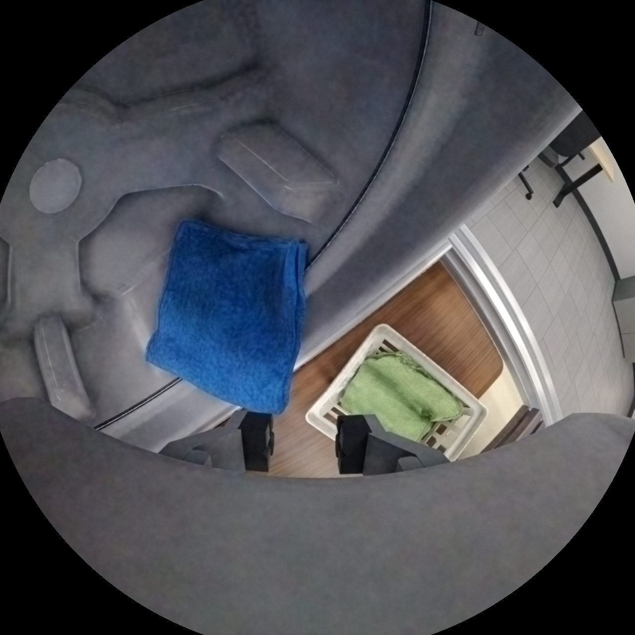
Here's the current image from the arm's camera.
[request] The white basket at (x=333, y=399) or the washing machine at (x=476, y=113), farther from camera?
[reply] the white basket
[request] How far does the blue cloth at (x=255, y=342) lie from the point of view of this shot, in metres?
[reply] 0.13 metres
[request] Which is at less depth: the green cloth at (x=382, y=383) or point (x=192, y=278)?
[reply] point (x=192, y=278)
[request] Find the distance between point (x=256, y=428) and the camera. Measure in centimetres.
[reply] 7 centimetres
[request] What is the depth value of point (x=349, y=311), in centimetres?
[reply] 14 centimetres
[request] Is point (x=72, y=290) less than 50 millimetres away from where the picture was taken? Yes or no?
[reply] no
